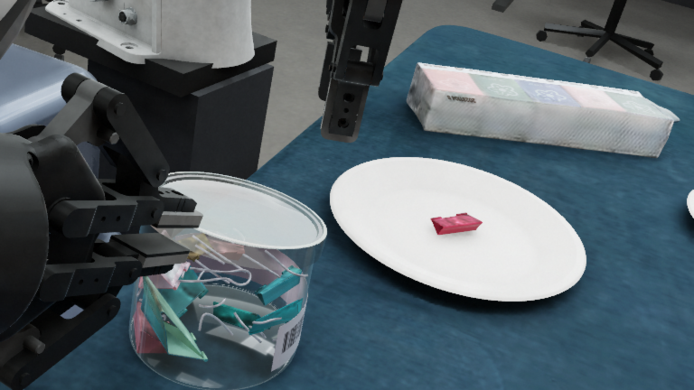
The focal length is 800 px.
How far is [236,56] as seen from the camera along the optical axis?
81.4 centimetres

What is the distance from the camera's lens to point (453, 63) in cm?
102.6

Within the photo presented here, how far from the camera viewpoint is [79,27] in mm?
804

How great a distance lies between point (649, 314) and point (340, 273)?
0.233 meters

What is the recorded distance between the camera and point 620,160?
2.784 ft

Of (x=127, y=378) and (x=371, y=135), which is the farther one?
(x=371, y=135)

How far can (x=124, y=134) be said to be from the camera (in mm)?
313

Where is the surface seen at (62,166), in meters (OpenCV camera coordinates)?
(-0.104, -0.010, 0.292)

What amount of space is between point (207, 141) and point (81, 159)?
20.79 inches

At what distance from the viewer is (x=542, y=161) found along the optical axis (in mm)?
804

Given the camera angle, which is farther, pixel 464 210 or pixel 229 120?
pixel 229 120

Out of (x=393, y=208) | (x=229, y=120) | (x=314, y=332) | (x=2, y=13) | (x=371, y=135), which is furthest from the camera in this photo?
(x=229, y=120)

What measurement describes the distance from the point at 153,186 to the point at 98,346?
146 mm

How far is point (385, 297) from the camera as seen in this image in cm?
54.2

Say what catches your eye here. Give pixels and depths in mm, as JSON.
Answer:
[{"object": "pink binder clip", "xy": [443, 223], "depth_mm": 624}]

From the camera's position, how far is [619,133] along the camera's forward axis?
0.851 metres

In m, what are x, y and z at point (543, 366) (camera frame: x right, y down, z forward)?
(0.126, 0.110, 0.510)

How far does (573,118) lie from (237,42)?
35.7 cm
